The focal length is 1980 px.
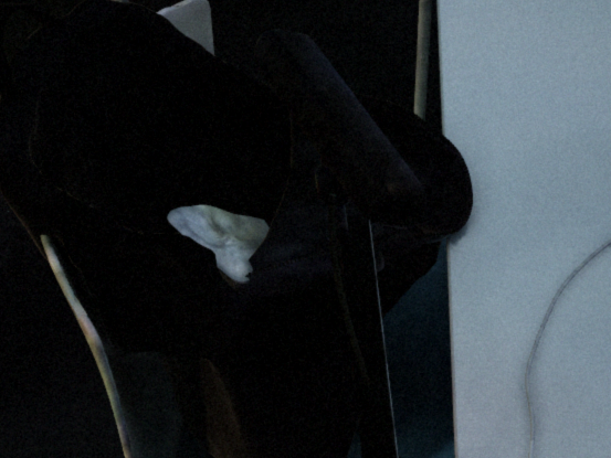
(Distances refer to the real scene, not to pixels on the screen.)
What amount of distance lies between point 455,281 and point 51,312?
115.4 centimetres

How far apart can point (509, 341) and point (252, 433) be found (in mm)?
264

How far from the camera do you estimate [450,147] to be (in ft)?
6.018

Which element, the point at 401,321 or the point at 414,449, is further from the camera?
the point at 401,321

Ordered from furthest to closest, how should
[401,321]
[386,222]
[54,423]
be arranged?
[54,423]
[401,321]
[386,222]

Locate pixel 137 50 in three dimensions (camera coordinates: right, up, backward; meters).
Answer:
(-0.161, 0.172, -1.899)

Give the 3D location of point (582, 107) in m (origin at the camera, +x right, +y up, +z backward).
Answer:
(0.263, 0.115, -1.885)

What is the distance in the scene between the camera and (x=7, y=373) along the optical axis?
2.722 metres

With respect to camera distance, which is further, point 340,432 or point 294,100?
point 340,432

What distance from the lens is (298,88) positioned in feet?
4.086

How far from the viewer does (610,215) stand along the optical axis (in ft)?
5.855

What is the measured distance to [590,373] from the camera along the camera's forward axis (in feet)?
5.457

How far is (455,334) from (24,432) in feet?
3.541

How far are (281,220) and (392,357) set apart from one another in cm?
29.3

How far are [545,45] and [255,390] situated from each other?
462 millimetres

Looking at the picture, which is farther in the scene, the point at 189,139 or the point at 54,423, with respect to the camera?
the point at 54,423

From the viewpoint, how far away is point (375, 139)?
1.216 metres

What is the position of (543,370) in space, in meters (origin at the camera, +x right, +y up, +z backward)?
(0.201, -0.119, -1.672)

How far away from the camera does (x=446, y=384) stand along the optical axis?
199.9 cm

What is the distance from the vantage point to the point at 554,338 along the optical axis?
169.4 centimetres

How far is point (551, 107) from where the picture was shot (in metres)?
1.890

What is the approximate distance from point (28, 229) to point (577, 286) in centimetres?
49.1

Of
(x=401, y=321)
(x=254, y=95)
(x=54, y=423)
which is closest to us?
(x=254, y=95)
